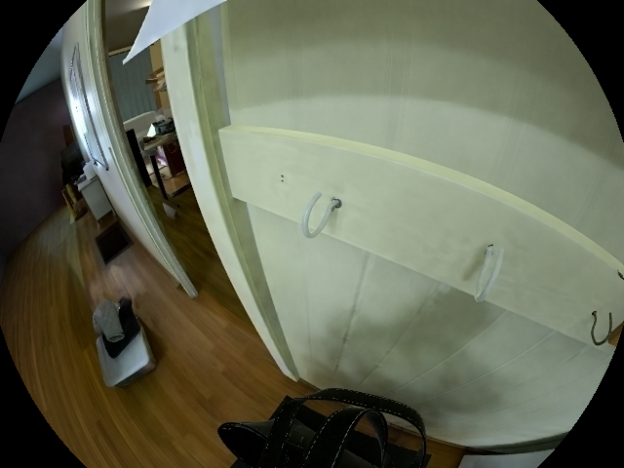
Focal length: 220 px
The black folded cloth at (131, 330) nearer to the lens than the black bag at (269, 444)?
no
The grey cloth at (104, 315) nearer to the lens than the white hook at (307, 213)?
no
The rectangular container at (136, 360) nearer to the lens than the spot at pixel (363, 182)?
no
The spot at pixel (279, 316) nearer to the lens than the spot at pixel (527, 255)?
no
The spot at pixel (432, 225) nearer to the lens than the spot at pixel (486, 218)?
no
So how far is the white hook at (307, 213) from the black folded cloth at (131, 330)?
1.522 metres
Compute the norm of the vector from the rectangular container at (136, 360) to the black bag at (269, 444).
1.241 metres
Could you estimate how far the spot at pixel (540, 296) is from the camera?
0.110 metres
